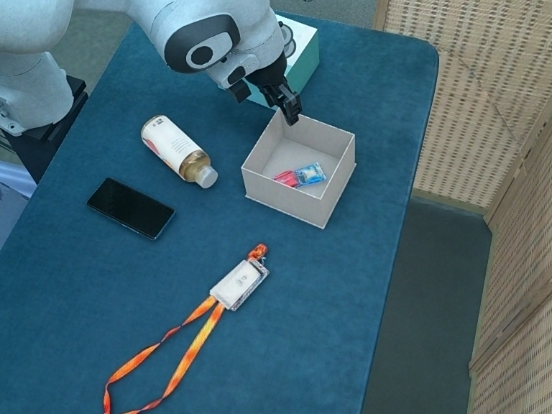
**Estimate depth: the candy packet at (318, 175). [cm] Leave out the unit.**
121.0

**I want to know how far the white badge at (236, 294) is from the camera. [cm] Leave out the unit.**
109.7

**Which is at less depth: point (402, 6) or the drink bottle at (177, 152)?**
drink bottle at (177, 152)

